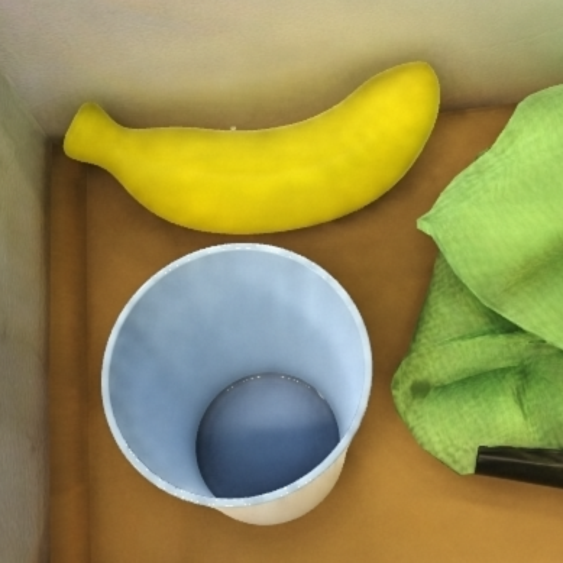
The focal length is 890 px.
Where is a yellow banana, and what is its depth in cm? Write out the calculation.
Position in the image: (290, 196)
Endpoints: (114, 175), (428, 136)
Size in the image = sqrt((428 - 114)^2 + (175 - 136)^2) = 316 px
Physical size: about 8.3 cm
Distance from the camera = focal length * physical size / size in the image = 890 * 8.3 / 316 = 23.4 cm
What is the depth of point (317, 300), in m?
0.17
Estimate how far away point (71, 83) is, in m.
0.22
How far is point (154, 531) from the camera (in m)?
0.21
